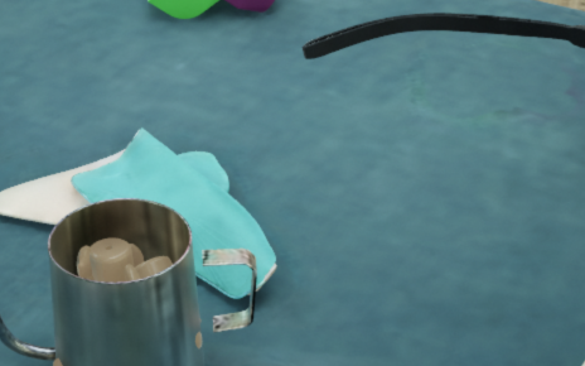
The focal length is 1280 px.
distance between the point at <233, 244> and the silver metal pitcher at <140, 331>: 121 mm
distance between the point at <228, 323> and the point at <257, 230>: 87 mm
distance between the point at <410, 19> and the point at <101, 266>: 189 mm
distance between the point at <217, 171> and the point at <83, 362>: 191 mm
